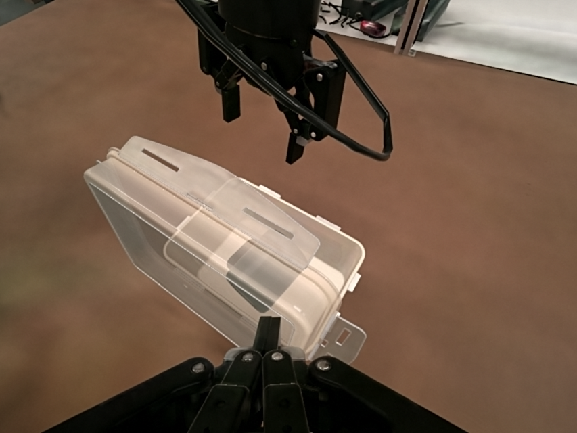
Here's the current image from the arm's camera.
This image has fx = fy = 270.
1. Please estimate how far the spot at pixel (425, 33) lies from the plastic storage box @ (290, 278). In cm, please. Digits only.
90.6
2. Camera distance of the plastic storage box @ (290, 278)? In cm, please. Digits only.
15.7
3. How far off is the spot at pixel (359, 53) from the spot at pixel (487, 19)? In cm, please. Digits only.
47.6
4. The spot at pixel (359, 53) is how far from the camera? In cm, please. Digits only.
74.4
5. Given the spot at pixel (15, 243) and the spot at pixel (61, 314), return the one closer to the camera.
spot at pixel (61, 314)
